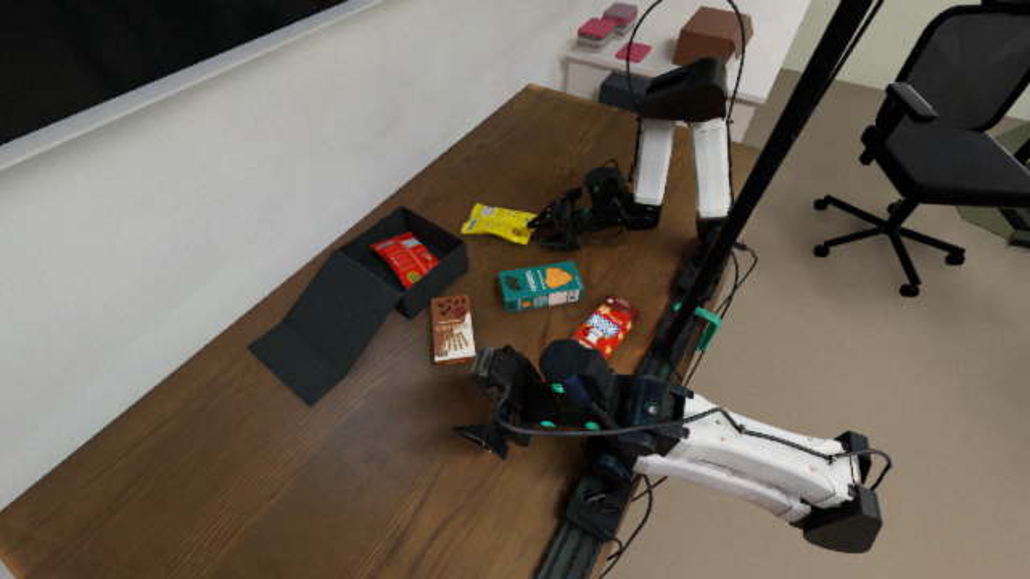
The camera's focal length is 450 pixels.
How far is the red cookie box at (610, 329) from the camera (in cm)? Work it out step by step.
Actual span ≈ 7.5 cm
Opposite edges: (591, 313), (622, 339)
Span in pixels = √((622 - 591)² + (339 - 313)²) = 40 px
Depth = focal length × actual span / span in pixels = 450 × 7.5 / 40 = 84.4 cm
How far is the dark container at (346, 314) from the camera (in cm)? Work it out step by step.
Actual span ≈ 43.5 cm
Opposite edges: (272, 372), (439, 226)
Span in pixels = √((439 - 272)² + (372 - 226)²) = 222 px
Depth = focal length × actual span / span in pixels = 450 × 43.5 / 222 = 88.2 cm
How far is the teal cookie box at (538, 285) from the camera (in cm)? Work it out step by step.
Actual span ≈ 16.6 cm
Opposite edges: (500, 292), (580, 279)
Span in pixels = √((580 - 500)² + (292 - 279)²) = 81 px
Depth = focal length × actual span / span in pixels = 450 × 16.6 / 81 = 92.2 cm
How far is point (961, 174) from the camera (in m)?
1.643
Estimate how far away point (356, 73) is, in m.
1.005
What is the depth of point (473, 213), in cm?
110.5
